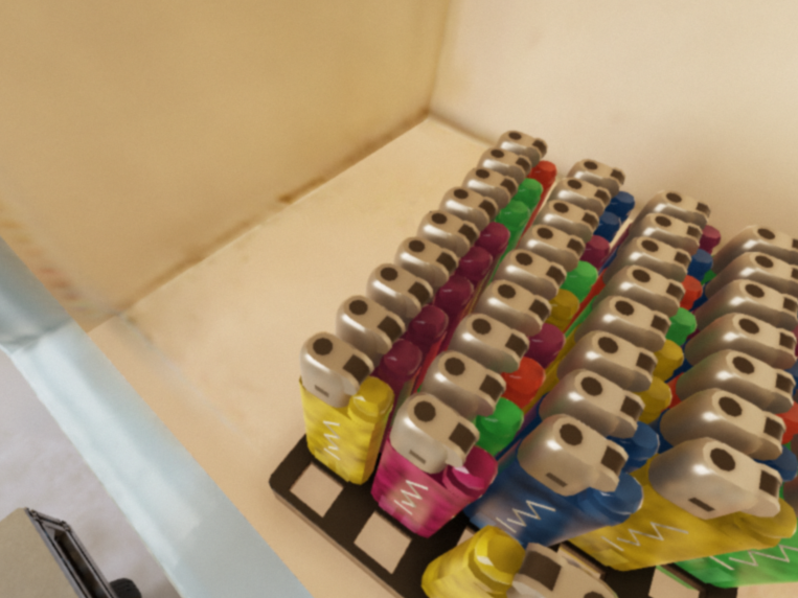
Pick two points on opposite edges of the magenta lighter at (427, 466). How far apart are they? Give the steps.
True size ≈ 2.3 cm
Endpoints: (387, 435), (473, 501)
Size in the image = √((473 - 387)² + (501 - 435)²) = 108 px
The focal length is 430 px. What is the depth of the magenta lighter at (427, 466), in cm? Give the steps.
Distance from the camera = focal length × true size / size in the image = 430 × 2.3 / 108 = 9.2 cm
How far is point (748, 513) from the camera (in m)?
0.084
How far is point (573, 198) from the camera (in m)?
0.131
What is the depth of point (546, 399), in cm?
10.1
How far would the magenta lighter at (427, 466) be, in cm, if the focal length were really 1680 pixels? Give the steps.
Distance from the camera = focal length × true size / size in the image = 1680 × 2.3 / 108 = 35.8 cm
